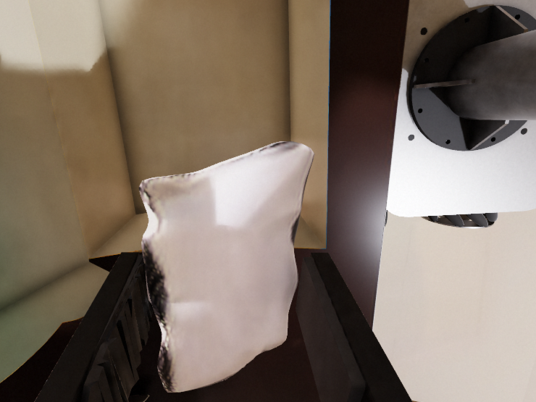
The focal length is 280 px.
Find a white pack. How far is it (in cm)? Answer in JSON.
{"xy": [195, 219], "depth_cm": 9.1}
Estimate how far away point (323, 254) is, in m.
0.103
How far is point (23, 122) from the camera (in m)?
0.114
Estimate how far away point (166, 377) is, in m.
0.112
